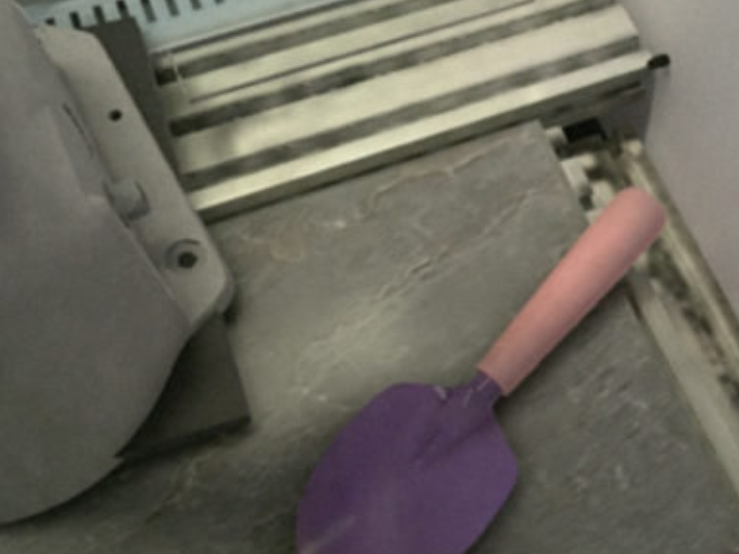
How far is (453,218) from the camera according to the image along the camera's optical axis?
1.181 feet

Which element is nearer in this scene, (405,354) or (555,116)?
(405,354)

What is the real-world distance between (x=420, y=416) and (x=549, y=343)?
0.060 meters

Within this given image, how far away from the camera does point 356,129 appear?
39.4cm

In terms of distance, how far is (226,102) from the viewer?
39.7 centimetres

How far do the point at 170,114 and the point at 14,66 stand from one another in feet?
0.342

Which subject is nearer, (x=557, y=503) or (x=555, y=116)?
(x=557, y=503)

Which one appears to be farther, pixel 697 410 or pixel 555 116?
pixel 555 116

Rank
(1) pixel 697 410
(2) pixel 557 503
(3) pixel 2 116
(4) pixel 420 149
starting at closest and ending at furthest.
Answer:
(3) pixel 2 116 < (2) pixel 557 503 < (1) pixel 697 410 < (4) pixel 420 149

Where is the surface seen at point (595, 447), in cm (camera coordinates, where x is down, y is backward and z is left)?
(6.9, -30.8, -9.2)

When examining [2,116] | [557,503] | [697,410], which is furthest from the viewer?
[697,410]

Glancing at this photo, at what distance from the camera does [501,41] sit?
1.320 feet

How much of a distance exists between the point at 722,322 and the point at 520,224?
0.385 ft

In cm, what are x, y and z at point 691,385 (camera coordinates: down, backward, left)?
(4.7, -32.6, -14.1)

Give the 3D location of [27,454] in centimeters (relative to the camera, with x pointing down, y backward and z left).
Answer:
(6.2, -28.6, 11.5)

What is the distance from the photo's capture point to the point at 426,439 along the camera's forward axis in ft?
0.981

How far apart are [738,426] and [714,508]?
0.071 m

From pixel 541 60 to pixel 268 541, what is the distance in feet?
0.850

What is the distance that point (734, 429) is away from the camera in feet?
1.141

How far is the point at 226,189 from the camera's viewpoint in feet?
1.236

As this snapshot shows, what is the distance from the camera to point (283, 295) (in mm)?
350

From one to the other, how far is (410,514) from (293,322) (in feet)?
0.336

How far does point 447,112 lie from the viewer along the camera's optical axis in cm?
38.6
